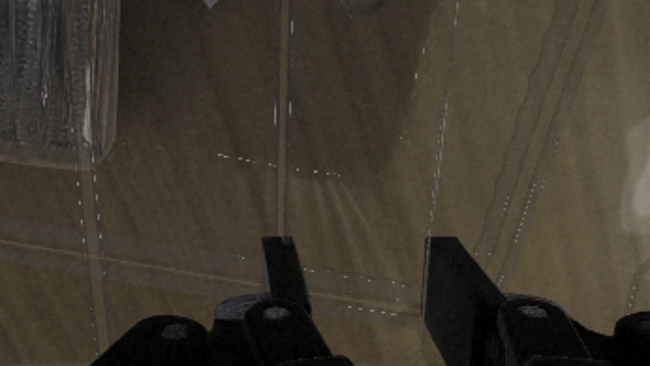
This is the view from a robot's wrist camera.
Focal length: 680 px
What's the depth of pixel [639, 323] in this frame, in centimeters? 12.6
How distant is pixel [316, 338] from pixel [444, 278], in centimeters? 4.9
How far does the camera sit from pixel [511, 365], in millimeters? 115
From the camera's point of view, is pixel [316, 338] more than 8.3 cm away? Yes
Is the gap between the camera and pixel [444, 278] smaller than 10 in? Yes
